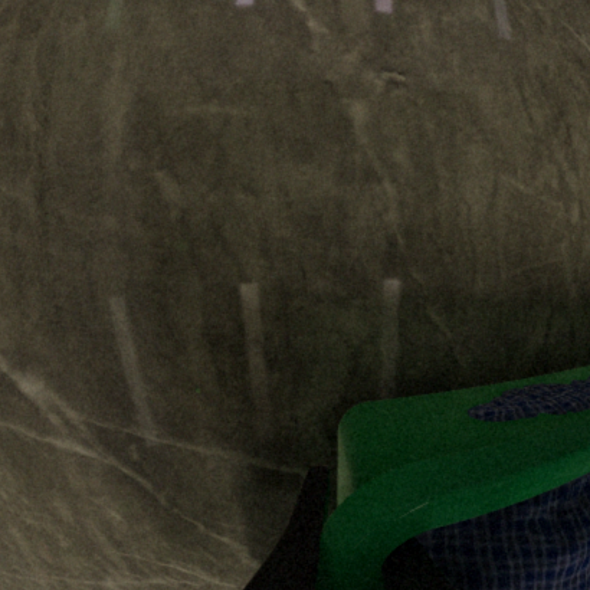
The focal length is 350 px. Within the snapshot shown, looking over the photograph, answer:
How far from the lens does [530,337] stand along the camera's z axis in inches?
5.04

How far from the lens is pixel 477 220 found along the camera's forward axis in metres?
0.115

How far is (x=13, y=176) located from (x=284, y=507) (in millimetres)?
180

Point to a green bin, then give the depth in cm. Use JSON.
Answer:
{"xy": [452, 466], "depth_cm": 5.7}

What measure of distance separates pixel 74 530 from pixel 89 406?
0.098 meters

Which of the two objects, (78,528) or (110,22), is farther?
(78,528)

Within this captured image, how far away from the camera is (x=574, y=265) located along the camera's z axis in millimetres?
121

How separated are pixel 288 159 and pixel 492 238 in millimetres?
79

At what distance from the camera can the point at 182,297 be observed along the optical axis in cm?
11.6

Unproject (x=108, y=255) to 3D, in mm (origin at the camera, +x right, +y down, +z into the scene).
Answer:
(-65, -14, 111)

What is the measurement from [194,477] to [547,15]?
0.847 ft

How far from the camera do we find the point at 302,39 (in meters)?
0.097

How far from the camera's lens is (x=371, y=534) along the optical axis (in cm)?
5.1

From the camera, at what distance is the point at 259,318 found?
119mm

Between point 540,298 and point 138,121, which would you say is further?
point 540,298

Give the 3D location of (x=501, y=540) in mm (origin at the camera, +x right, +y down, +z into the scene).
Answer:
(61, 74, 75)

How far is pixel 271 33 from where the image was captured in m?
0.096
